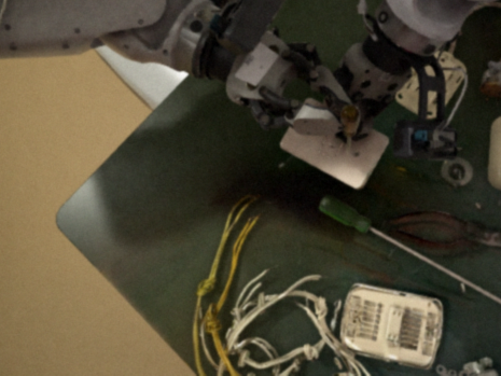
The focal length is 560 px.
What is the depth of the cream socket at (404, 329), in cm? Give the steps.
Physical size ≈ 11.2 cm
Opposite edges: (342, 315), (440, 337)
Size in the image = sqrt((440 - 342)^2 + (337 - 315)^2) = 100 px
Distance = focal length * physical size / size in the image = 560 * 11.2 / 100 = 62.7 cm
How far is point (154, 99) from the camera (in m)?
1.20
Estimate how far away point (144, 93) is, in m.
1.21
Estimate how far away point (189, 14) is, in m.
0.55
